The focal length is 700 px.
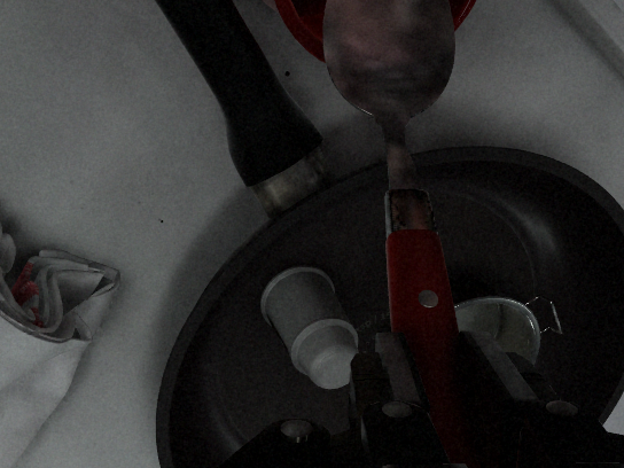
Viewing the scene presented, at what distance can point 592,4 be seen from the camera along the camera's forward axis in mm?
365

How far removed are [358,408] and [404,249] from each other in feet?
0.175

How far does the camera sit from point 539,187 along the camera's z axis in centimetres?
41.7

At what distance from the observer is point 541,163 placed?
365mm

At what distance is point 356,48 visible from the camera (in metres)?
0.224

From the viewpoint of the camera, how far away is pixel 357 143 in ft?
1.277

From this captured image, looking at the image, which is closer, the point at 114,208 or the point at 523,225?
the point at 114,208

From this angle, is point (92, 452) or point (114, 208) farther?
point (92, 452)

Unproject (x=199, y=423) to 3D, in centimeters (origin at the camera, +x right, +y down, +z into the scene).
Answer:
(-7.1, 12.0, 43.2)

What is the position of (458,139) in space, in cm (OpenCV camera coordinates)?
(8.4, -5.4, 40.9)

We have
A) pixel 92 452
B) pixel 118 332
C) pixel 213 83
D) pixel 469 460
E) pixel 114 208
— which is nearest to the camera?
pixel 469 460

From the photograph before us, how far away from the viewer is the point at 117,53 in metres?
0.326

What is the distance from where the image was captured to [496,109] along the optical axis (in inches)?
16.06

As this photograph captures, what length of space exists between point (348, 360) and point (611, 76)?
9.09 inches

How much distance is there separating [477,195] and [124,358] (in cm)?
23.4

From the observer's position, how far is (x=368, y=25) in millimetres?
225

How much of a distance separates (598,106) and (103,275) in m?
0.306
